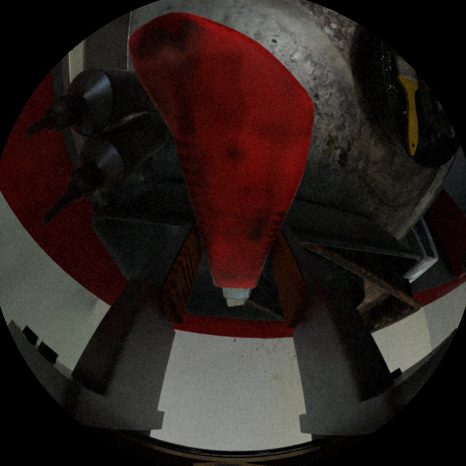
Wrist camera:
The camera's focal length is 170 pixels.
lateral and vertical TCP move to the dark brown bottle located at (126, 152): 10.0 centimetres left; 4.5 centimetres up
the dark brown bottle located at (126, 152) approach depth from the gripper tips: 7.5 centimetres
